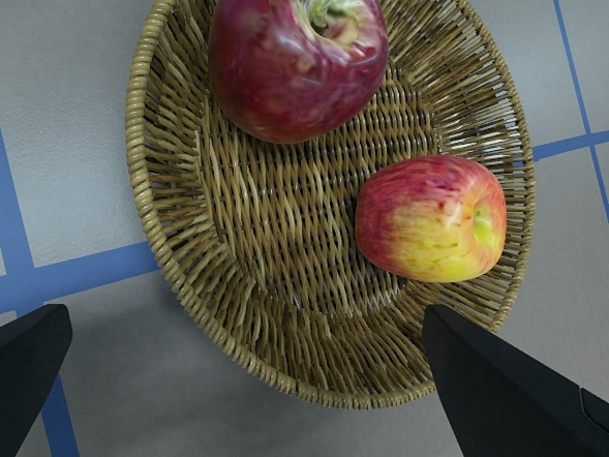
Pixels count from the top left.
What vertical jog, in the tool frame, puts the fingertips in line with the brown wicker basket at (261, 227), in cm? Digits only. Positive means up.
-2.6
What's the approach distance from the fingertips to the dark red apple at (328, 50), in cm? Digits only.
7.9
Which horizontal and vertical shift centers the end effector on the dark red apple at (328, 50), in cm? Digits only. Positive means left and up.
[-2.6, +6.3]
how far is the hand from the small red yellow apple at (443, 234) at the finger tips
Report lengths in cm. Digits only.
11.5
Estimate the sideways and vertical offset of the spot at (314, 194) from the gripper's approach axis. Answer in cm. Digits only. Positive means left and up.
[-2.9, -1.4]
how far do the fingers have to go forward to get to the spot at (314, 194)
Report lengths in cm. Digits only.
13.7
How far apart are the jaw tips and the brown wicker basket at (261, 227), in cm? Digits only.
11.9
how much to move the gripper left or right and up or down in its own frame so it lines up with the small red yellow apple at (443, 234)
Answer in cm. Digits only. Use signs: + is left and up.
[-8.1, -1.3]
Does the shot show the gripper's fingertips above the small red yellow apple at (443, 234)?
no
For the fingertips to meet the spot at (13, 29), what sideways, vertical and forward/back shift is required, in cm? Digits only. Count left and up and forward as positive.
[+11.0, +7.2, +11.4]
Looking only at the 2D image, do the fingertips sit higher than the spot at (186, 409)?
yes
